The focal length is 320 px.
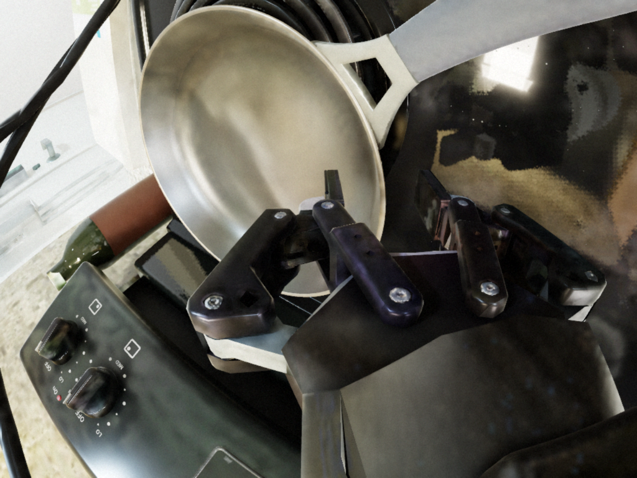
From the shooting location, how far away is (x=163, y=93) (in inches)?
8.59

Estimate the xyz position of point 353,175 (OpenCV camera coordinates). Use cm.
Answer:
(2.2, -4.0, 19.9)

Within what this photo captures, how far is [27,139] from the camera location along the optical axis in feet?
3.124

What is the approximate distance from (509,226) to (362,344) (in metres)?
0.084

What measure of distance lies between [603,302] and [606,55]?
0.518 feet

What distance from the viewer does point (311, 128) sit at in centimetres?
19.5

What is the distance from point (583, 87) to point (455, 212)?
100mm

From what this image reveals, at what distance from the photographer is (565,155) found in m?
0.132

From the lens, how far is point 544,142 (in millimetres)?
136

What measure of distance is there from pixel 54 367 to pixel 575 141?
450 millimetres

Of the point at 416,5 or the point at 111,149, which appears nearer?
the point at 416,5

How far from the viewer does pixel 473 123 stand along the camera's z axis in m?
0.155

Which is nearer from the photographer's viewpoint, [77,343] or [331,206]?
[331,206]

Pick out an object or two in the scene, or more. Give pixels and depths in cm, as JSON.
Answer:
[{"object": "stove knob", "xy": [96, 401], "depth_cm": 20.0}]

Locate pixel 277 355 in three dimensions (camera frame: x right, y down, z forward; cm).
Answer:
(-1.1, 3.0, 7.9)

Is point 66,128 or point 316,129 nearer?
point 316,129

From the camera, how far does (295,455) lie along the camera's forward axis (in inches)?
7.50

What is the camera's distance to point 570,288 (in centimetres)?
8.0
